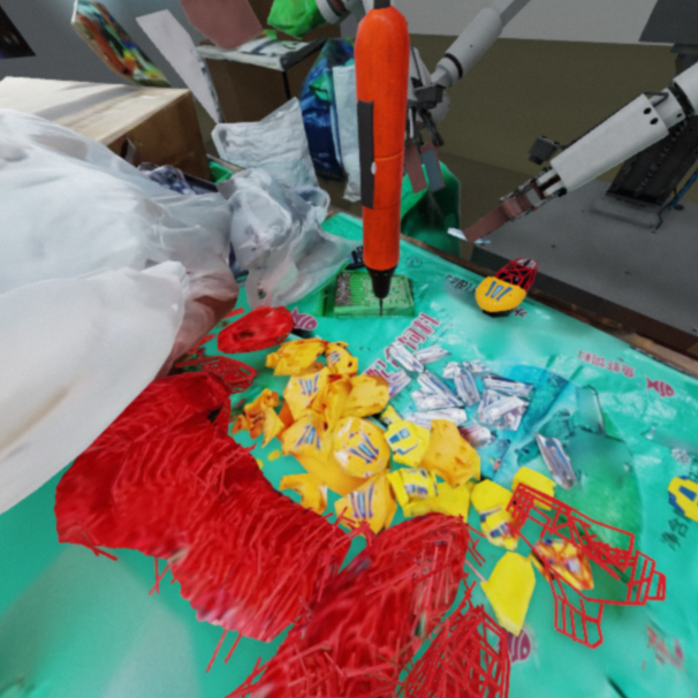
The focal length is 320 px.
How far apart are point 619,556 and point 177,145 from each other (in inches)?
37.79

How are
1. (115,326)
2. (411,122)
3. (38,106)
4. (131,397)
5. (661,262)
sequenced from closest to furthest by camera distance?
(115,326), (131,397), (411,122), (38,106), (661,262)

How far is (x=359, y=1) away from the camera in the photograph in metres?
0.435

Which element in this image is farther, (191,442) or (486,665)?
(191,442)

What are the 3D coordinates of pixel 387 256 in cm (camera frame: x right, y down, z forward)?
(3.9, -10.0, 32.4)

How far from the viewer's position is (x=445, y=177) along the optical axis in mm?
847

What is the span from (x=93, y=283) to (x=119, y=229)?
10.8 cm

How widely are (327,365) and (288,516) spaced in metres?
0.198

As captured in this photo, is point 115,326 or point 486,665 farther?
point 486,665

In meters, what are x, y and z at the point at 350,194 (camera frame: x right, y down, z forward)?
(0.005, -0.986, 1.890)

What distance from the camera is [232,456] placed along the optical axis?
36.5 cm

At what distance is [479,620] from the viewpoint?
27.1 centimetres

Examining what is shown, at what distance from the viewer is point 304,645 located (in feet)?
0.911

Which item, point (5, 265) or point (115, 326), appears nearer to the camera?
point (115, 326)

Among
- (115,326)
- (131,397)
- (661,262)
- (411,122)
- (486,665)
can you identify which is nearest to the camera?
(115,326)

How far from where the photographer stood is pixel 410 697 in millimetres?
281

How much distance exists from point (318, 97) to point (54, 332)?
2016 mm

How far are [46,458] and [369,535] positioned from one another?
262 mm

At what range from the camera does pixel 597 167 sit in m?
0.316

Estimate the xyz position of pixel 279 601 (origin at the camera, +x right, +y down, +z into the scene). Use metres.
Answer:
(-0.059, 0.206, 0.278)

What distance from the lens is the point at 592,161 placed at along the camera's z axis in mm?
315

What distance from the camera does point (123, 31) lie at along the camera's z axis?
0.696m

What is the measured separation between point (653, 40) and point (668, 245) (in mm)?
545
